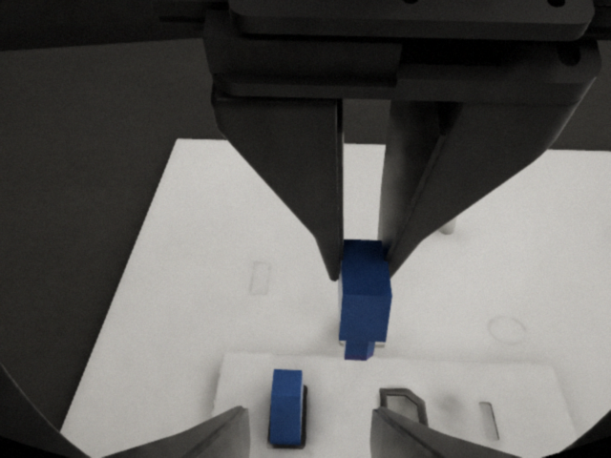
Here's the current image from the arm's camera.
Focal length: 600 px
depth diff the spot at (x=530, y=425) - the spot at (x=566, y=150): -5.8 in
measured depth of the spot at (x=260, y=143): 4.2 in
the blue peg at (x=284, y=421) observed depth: 7.2 in
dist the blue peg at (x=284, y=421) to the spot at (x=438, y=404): 2.1 in
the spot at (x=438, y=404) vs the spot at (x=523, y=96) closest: the spot at (x=523, y=96)
